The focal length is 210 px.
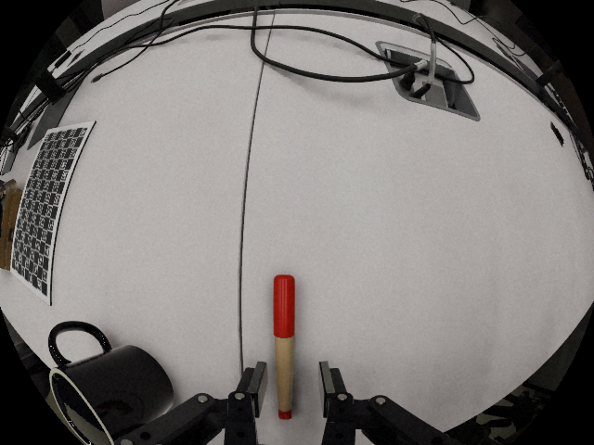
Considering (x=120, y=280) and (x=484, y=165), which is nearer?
(x=120, y=280)

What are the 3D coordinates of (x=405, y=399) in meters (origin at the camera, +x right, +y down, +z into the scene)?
(0.106, 0.173, 0.137)

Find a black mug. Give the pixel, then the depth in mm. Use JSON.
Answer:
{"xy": [120, 375], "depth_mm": 92}

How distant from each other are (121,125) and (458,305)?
0.467 metres

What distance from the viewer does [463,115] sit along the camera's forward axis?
213 millimetres

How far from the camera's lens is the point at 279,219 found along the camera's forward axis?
0.578 ft

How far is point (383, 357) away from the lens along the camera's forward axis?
0.490 feet

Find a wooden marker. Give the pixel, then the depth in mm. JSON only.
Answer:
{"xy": [287, 344], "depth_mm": 139}

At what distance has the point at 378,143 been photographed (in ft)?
0.642

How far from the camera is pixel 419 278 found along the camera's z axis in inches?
6.52

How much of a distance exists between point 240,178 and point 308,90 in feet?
0.432

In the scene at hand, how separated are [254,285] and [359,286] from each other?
0.086 meters

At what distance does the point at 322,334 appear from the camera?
155 mm

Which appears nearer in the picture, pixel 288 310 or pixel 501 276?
pixel 288 310

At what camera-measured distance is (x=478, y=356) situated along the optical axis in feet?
0.470

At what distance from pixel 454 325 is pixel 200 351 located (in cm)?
24.2

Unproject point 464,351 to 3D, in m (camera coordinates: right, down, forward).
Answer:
(0.179, 0.138, 0.146)

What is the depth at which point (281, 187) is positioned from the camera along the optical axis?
0.599 ft

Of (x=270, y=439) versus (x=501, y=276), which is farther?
(x=501, y=276)
